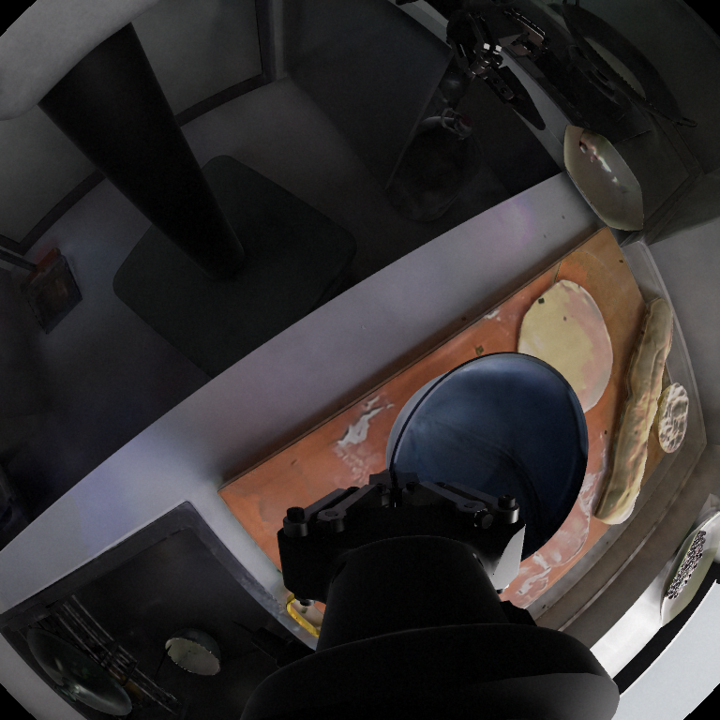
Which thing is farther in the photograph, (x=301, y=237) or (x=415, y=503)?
(x=301, y=237)

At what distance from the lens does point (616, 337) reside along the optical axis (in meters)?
0.381

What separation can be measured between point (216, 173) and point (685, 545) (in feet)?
4.629

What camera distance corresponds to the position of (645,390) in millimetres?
341

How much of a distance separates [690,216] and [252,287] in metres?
1.008

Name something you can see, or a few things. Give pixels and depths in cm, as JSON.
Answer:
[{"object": "sink rack", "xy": [113, 646], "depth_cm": 32.8}, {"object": "dish", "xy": [606, 176], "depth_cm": 42.0}, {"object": "whitish wrinkled food", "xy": [673, 404], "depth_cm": 36.9}, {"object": "long cream dough log", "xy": [655, 353], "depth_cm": 34.8}, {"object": "bowl", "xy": [195, 651], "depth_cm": 46.4}]

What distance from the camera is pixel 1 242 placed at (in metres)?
0.776

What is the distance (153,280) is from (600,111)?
47.88 inches

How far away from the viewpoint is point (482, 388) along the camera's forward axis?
11.51 inches

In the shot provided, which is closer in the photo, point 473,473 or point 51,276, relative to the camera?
point 473,473

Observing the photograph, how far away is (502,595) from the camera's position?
34.3cm

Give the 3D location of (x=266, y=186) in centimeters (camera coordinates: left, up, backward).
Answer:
(27.8, 51.9, -87.6)

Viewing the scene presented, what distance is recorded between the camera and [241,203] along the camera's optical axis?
0.865 metres

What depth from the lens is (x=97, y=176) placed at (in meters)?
0.983

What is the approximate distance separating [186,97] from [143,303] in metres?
0.952

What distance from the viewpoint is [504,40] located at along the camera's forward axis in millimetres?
172

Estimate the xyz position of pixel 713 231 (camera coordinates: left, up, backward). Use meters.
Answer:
(-0.490, 0.178, -0.246)

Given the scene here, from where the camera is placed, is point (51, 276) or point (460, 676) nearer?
point (460, 676)
